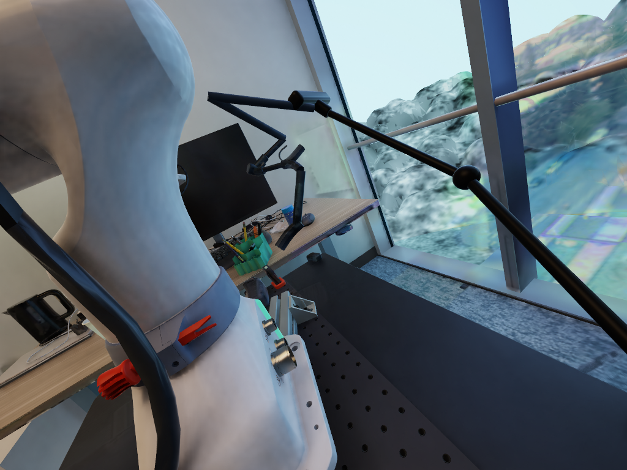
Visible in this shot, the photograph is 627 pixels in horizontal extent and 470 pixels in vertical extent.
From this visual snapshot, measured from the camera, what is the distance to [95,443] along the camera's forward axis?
1.294 ft

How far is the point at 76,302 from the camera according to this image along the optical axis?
18.4 centimetres

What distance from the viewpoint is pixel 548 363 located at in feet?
0.801

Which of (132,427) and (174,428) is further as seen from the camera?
(132,427)

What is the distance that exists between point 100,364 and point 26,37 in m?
0.807

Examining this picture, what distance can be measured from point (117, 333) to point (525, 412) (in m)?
0.337

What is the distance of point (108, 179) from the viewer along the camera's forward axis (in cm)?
16.6

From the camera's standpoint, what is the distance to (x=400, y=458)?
0.705ft

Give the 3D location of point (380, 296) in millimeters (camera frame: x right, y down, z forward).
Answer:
(121, 111, 434)

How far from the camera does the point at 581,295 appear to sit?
22.1cm

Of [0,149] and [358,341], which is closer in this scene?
[0,149]

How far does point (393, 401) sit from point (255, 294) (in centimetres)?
34.5

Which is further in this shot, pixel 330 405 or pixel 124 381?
pixel 330 405

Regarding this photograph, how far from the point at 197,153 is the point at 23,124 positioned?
3.383 feet

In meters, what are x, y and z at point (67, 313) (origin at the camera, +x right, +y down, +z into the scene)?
(-1.097, 0.350, 1.071)

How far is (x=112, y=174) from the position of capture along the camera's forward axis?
167 millimetres

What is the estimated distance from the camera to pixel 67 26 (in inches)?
5.55
